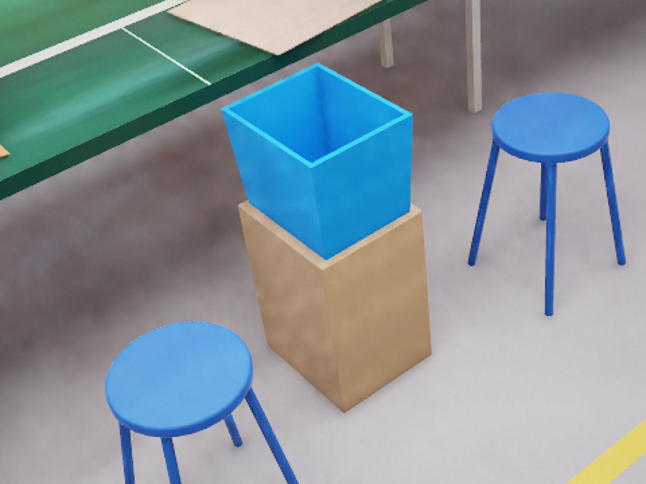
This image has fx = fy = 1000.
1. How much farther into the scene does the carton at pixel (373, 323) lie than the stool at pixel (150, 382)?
About 0.39 m
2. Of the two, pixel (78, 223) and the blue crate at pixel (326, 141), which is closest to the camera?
The blue crate at pixel (326, 141)
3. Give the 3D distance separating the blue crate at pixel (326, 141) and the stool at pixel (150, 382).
About 0.75 m
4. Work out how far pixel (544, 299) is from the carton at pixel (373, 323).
About 0.56 m
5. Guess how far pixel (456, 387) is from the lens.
About 2.38 m
